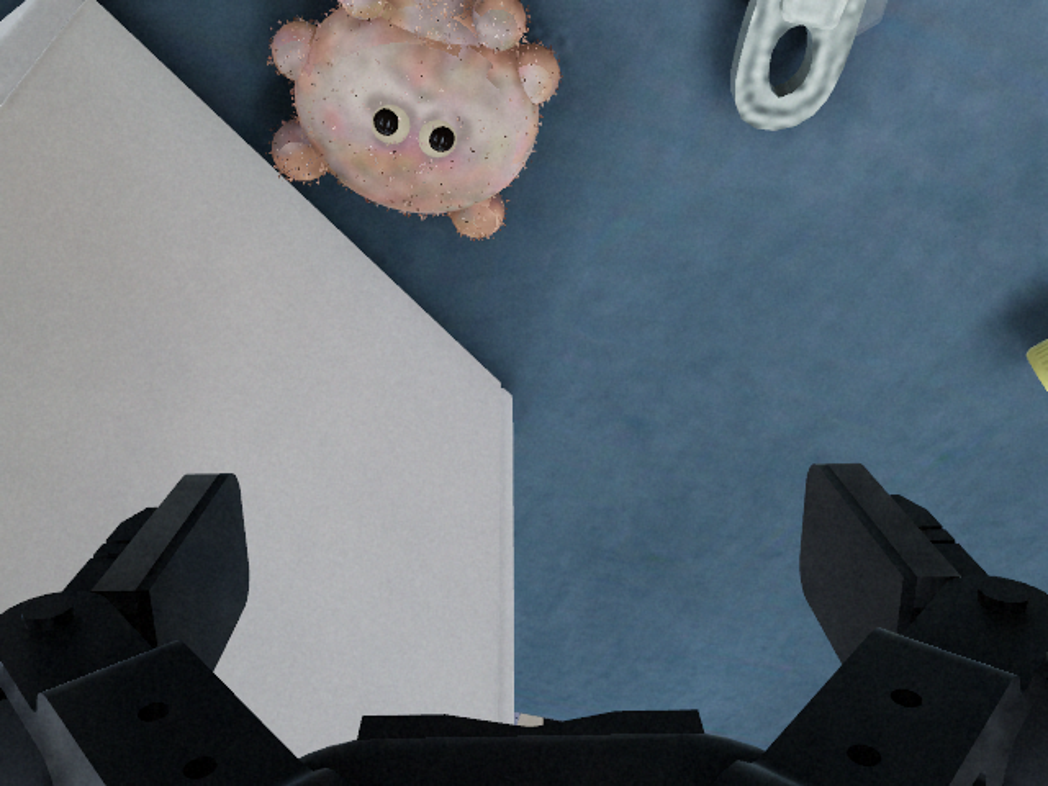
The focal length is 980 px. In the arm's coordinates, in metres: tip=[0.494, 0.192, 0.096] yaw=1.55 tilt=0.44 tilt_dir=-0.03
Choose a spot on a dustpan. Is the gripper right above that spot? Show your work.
Dustpan: pixel (813, 74)
Spot straight below the gripper: (517, 93)
Gap right in the image ~ 0.081 m
Gap up in the image ~ -0.001 m
Image right, in the arm's axes = (cos(yaw), sin(yaw)) = (cos(1.55), sin(1.55)) = (0.021, 1.000)
Image up, in the arm's axes = (-sin(yaw), cos(yaw)) = (-1.000, 0.021)
Move = gap right * image right + gap up * image up = 0.081 * (0.021, 1.000) + (-0.001) * (-1.000, 0.021) = (0.003, 0.081) m
Target = tip + move = (0.494, 0.192) + (0.003, 0.081) = (0.497, 0.273) m
Distance to move = sqrt(0.003**2 + 0.081**2) = 0.081 m
Lined up (within 0.02 m)? 0.081 >= 0.02, so no
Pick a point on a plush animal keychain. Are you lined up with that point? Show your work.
Plush animal keychain: pixel (446, 125)
Spot straight below the gripper: (517, 93)
Gap right in the image ~ -0.019 m
Gap up in the image ~ -0.002 m
Image right, in the arm's axes = (cos(yaw), sin(yaw)) = (cos(1.55), sin(1.55)) = (0.021, 1.000)
Image up, in the arm's axes = (-sin(yaw), cos(yaw)) = (-1.000, 0.021)
Move = gap right * image right + gap up * image up = -0.019 * (0.021, 1.000) + (-0.002) * (-1.000, 0.021) = (0.002, -0.019) m
Target = tip + move = (0.494, 0.192) + (0.002, -0.019) = (0.496, 0.173) m
Distance to move = sqrt(0.002**2 + (-0.019)**2) = 0.019 m
Lined up (within 0.02 m)? 0.019 < 0.02, so yes
